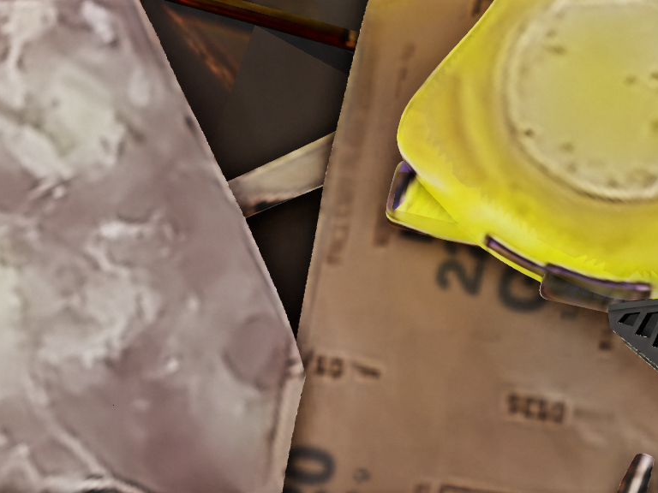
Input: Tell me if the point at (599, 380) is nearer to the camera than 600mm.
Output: Yes
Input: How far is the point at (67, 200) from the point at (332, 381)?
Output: Approximately 70mm
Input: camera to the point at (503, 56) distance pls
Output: Approximately 345mm
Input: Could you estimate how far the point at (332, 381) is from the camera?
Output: Approximately 364mm
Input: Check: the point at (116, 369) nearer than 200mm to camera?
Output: No
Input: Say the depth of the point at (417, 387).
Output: Approximately 364mm
